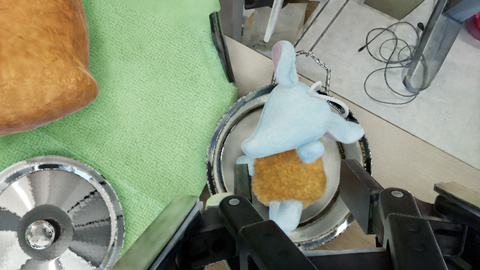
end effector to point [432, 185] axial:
1.5 inches
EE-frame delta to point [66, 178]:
left by 5.5 inches, then down by 0.7 inches, then forward by 1.4 inches
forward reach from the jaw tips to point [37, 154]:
1.8 inches
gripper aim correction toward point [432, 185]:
right by 4.2 inches, then down by 1.1 inches
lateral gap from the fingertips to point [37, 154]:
left by 6.3 inches
